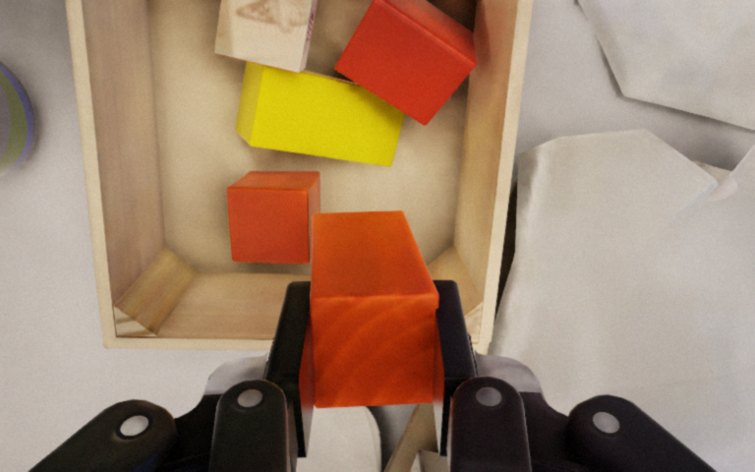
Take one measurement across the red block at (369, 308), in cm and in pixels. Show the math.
Actual size: about 2.8 cm
Edge pixels: (310, 310), (438, 306)
Apparent size = sqrt((438 - 310)^2 + (310 - 306)^2) = 128 px
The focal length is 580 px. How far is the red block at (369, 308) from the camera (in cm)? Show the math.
Depth = focal length * actual size / apparent size = 580 * 2.8 / 128 = 12.7 cm
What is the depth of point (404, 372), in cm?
13.3
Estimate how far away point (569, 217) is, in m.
0.201
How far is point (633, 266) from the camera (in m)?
0.197
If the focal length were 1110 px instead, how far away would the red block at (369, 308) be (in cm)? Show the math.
Depth = focal length * actual size / apparent size = 1110 * 2.8 / 128 = 24.3 cm
